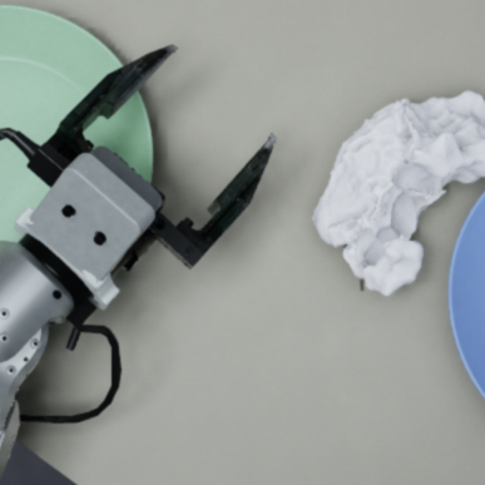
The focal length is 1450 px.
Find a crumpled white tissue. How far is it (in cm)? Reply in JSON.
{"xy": [470, 147], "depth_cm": 83.0}
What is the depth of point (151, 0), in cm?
89.5
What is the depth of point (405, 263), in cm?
80.8
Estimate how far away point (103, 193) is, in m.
0.67
